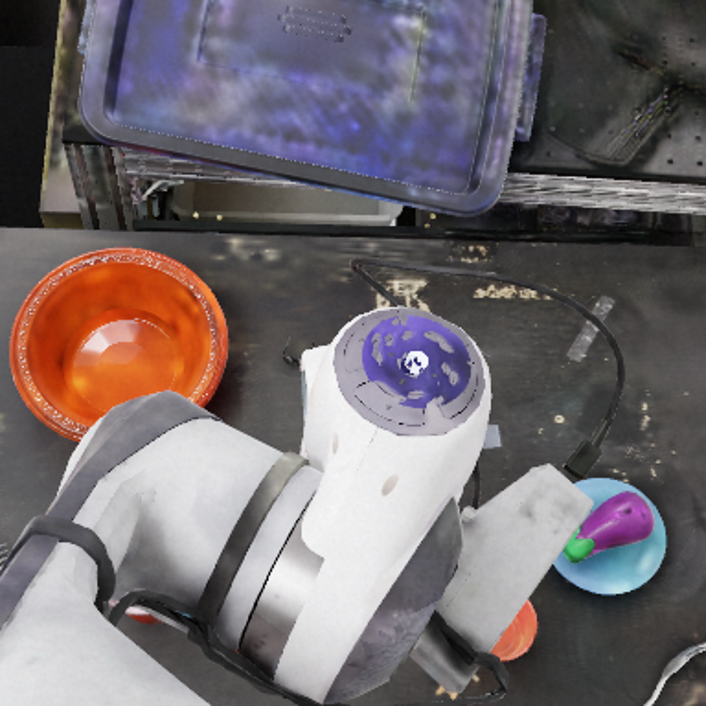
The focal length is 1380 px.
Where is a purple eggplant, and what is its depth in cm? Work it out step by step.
Position in the image: (618, 526)
Endpoints: (598, 505), (613, 547)
Span in the image = √((613 - 598)² + (547 - 505)²) = 45 px
Real span ≈ 3.5 cm
Depth = focal length · real span / span in the image = 1380 · 3.5 / 45 = 107.3 cm
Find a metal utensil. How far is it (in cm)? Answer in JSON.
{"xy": [681, 660], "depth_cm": 107.2}
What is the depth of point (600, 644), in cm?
109.7
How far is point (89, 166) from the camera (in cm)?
120.9
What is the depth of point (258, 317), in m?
1.199
